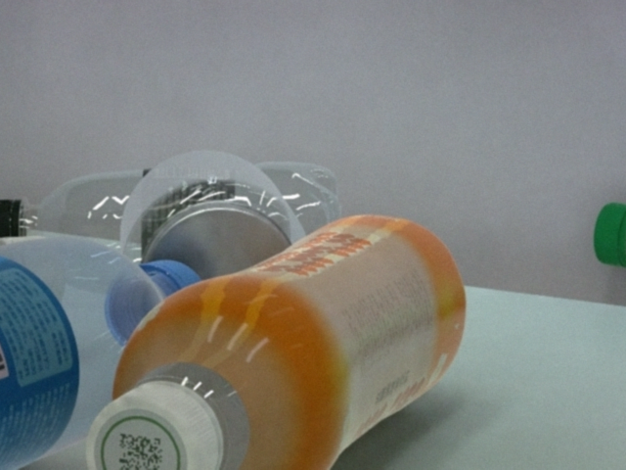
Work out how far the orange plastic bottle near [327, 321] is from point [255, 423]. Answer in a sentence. Measured point to point, the orange plastic bottle near [327, 321] and point [255, 423] are 1.7 inches apart.
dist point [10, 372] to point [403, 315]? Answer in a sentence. The 3D distance between point [10, 372] and point [403, 315] comes to 5.2 inches.
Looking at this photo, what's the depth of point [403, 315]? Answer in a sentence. The camera depth at point [403, 315] is 22.6 inches.
